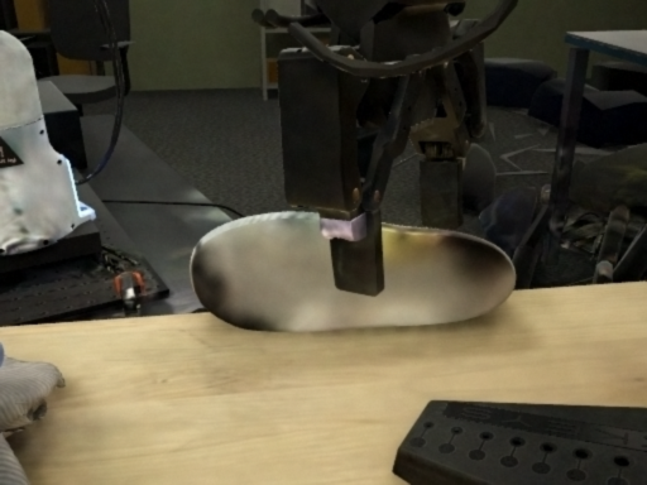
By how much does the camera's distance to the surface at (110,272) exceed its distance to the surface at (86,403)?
Along the optical axis, the surface at (110,272) is offset behind the surface at (86,403) by 40.9 cm.
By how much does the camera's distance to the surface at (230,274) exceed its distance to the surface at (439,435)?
Along the optical axis, the surface at (230,274) is offset behind the surface at (439,435) by 12.7 cm.
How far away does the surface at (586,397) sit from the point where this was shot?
The depth of the surface at (586,397) is 41.9 cm.
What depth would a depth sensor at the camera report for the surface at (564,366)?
The photo places the surface at (564,366) at a depth of 44.9 cm.
